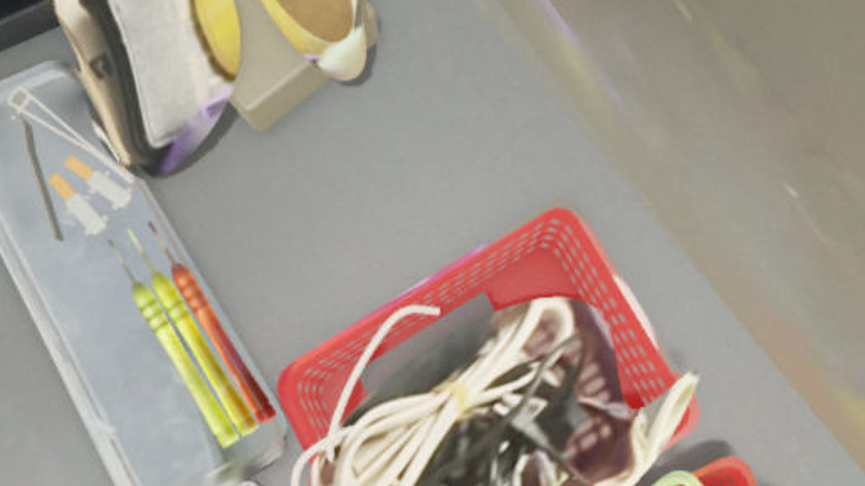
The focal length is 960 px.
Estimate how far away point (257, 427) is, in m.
0.503
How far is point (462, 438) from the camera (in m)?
0.456
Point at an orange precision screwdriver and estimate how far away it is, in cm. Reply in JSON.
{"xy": [252, 396], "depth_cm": 49.6}
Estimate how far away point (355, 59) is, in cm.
49.5
